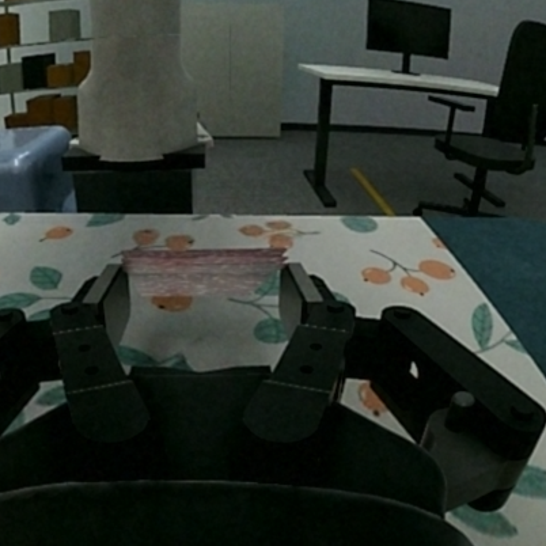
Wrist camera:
estimated 3D distance, the spot at pixel <257, 398> to the thin rectangular slab at <179, 283> ... 11.8 cm
estimated 3D distance, the spot at pixel <439, 356> to the spot at pixel <185, 243> ... 23.9 cm
estimated 3D distance, the spot at pixel <59, 399> to the spot at pixel <109, 150> ... 34.3 cm
estimated 3D distance, the spot at pixel <8, 364> to the spot at pixel <93, 87> ... 42.2 cm
nearest to cam (the thin rectangular slab at <179, 283>|the spot at pixel <257, 398>) ... the spot at pixel <257, 398>
the spot at pixel <109, 150> distance from viewpoint ... 43.8 cm
